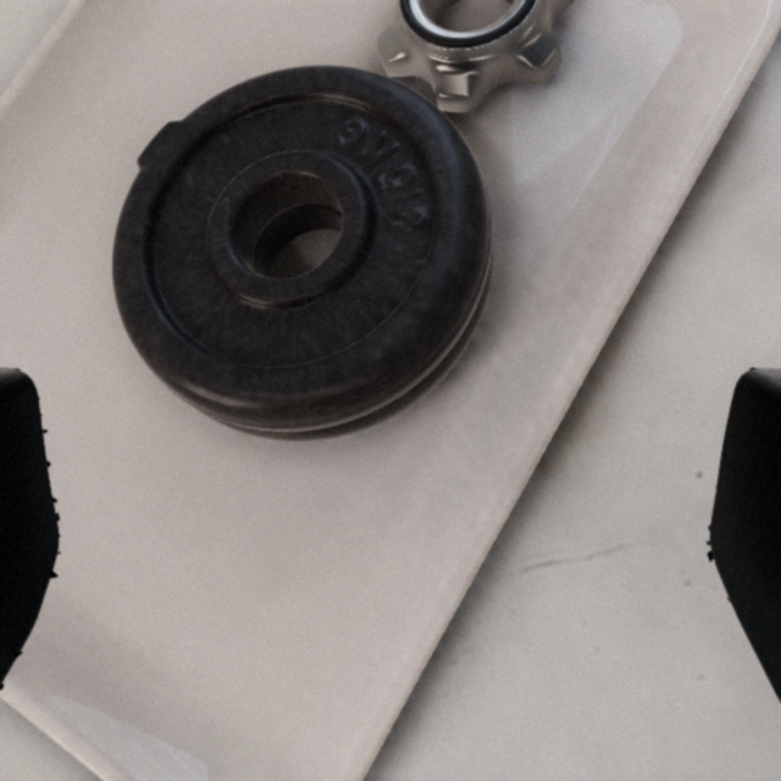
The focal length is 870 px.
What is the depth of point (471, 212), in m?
0.194
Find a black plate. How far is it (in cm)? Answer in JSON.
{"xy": [387, 156], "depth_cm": 20.5}
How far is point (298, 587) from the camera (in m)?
0.207
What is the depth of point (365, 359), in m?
0.188
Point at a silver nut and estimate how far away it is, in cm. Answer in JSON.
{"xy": [477, 72], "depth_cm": 22.8}
